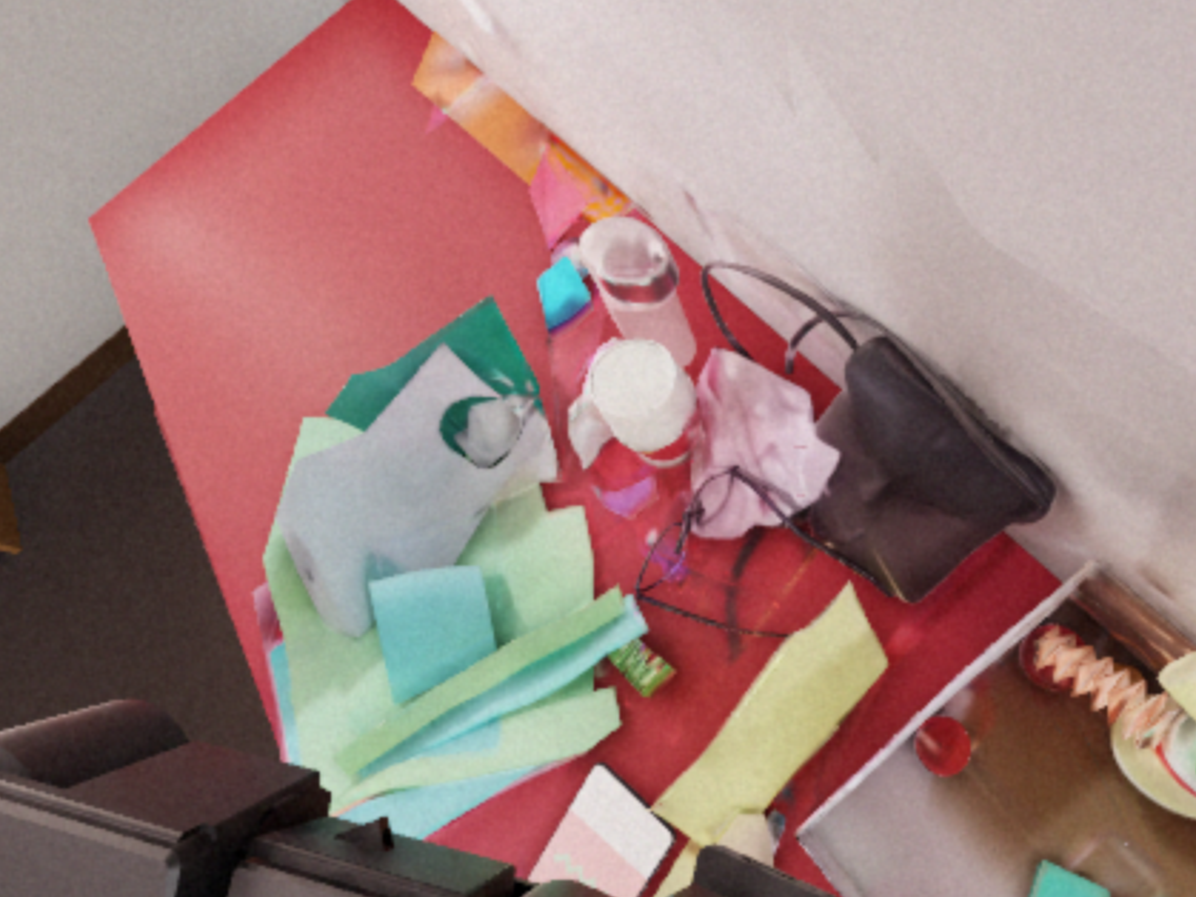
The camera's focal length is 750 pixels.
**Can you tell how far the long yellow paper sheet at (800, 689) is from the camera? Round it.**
55 cm

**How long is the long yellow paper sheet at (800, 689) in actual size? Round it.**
21 cm

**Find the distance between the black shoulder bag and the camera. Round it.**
54 cm

